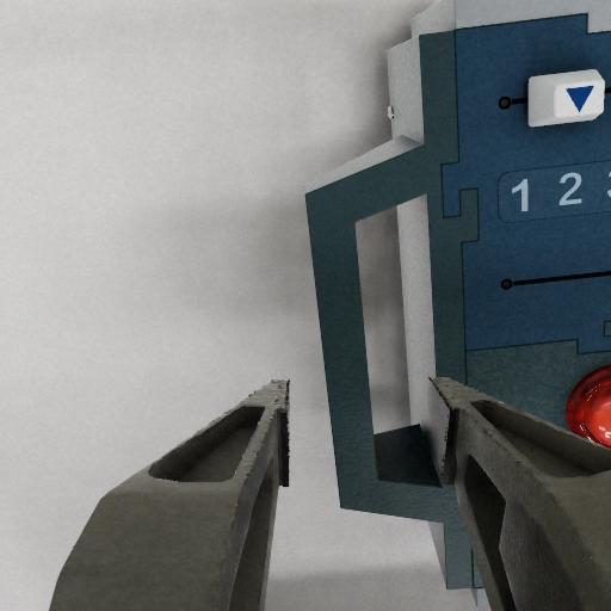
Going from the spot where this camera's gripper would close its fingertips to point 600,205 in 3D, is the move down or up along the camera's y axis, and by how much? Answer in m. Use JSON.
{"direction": "up", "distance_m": 0.055}

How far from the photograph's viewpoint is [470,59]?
0.596 ft

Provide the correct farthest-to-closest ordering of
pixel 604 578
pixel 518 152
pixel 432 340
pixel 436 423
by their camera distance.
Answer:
1. pixel 432 340
2. pixel 518 152
3. pixel 436 423
4. pixel 604 578

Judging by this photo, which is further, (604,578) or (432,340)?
(432,340)

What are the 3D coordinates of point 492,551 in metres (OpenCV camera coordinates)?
(0.034, 0.045, 0.114)

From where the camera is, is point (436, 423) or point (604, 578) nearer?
point (604, 578)

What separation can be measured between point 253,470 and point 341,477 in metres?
0.137

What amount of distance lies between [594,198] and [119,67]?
0.188 m

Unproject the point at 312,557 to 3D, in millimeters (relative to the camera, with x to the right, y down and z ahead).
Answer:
(4, 135, 337)

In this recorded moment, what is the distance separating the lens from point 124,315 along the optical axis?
11.51 inches

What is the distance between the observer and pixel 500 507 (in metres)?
0.120

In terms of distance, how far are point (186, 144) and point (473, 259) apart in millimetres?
135

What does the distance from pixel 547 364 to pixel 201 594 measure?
16.9 cm

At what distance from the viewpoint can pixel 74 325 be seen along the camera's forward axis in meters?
0.294

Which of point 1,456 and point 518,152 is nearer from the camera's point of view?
point 518,152

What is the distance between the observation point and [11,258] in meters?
0.283

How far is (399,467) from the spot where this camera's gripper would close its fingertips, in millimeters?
96

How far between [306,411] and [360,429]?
90 millimetres

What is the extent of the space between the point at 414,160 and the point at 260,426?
0.360 ft

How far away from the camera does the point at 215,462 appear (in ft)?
0.363

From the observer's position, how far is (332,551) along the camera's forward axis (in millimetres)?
336

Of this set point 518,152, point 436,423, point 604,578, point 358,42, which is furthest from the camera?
point 358,42

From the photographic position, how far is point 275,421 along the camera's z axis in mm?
123

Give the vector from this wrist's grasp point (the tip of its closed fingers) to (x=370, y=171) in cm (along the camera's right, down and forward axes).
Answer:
(0.7, -6.5, 4.1)

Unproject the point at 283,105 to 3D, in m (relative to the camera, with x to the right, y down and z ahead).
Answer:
(-0.009, -0.083, 0.262)

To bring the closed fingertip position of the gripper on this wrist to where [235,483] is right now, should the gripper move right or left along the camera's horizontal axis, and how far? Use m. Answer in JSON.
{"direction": "left", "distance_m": 0.023}

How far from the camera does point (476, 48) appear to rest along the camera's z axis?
0.181m
